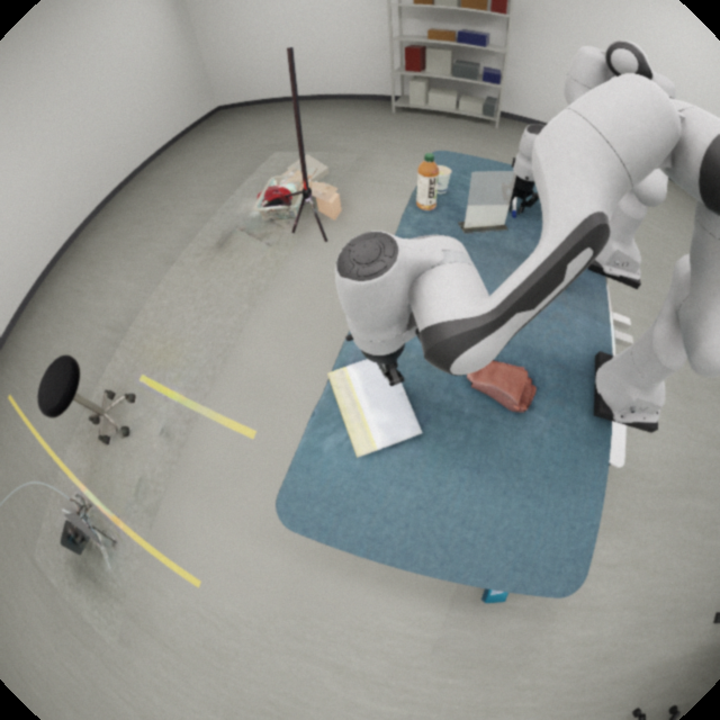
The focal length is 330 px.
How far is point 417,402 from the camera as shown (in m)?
0.713

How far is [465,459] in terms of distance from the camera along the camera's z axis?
64.4cm

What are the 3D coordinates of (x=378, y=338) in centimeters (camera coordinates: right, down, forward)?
(2.4, -2.9, 43.7)

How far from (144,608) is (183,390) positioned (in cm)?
119.6

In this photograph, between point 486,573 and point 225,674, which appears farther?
point 225,674

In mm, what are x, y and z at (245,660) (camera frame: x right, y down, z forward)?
(-499, 1315, 963)

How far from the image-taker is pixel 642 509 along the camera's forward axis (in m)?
1.099

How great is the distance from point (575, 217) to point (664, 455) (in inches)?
72.72

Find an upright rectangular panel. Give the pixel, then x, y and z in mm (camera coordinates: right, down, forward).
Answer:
[484, 215], at (389, -453, 922)

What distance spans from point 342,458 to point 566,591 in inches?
22.69

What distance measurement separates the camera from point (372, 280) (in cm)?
33.5

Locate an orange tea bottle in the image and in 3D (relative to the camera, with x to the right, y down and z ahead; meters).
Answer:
(428, 191), at (0.216, -0.534, 0.946)

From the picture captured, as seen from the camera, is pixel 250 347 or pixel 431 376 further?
pixel 250 347

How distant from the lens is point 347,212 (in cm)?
217.7

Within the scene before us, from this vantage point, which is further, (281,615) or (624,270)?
(281,615)

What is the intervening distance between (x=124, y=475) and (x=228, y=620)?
933 mm

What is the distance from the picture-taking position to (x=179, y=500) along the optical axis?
1.336 meters

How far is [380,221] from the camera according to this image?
6.890 ft

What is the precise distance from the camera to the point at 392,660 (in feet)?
3.130
